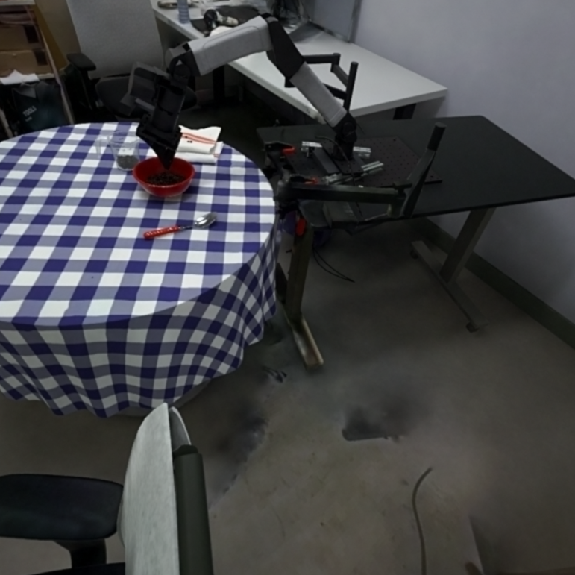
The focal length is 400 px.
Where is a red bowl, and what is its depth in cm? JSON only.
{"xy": [147, 167], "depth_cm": 111.9}
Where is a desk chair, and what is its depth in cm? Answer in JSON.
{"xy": [110, 9], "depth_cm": 215.3}
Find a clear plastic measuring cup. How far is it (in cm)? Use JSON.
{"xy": [123, 159], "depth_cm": 113.5}
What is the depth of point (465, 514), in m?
1.32
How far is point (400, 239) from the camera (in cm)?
229.1
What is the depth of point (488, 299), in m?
2.02
